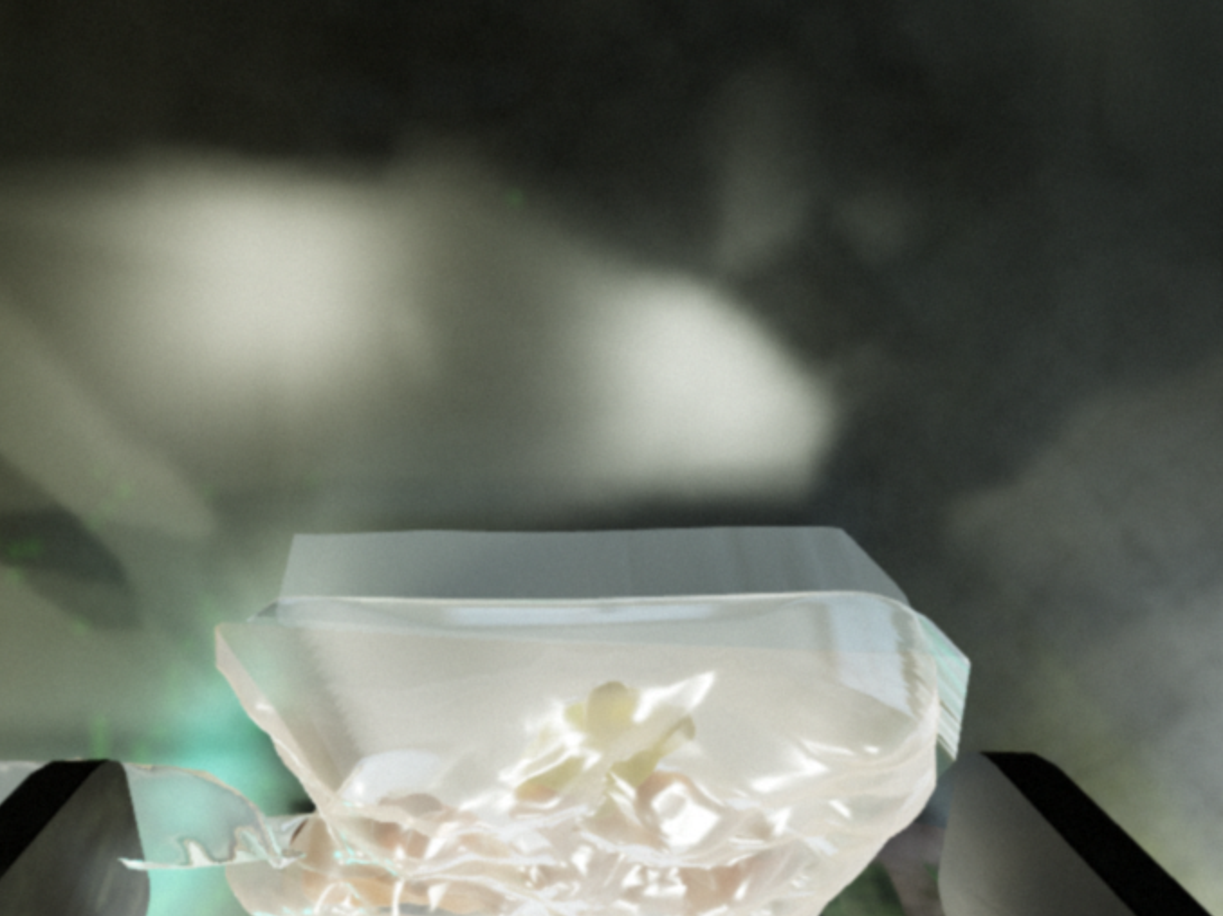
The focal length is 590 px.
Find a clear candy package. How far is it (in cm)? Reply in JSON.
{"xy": [695, 669], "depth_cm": 5.1}
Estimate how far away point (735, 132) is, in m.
0.04
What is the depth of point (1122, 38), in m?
0.04
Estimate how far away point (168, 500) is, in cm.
6.1
